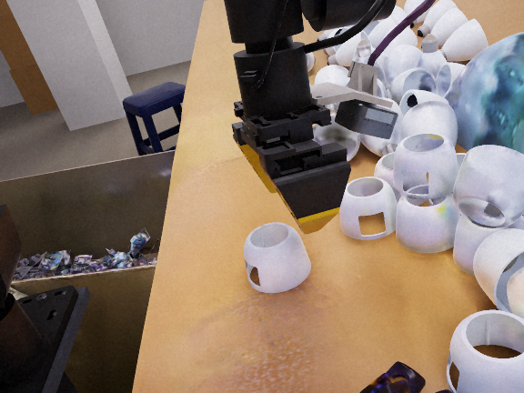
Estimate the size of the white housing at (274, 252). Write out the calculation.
Physical size: about 7.4 cm
Edges: (267, 223), (284, 290)
Apparent size = sqrt((284 - 267)^2 + (290 - 223)^2) = 69 px
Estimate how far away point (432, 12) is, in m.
1.108
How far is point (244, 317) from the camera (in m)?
0.442
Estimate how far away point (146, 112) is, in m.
2.193
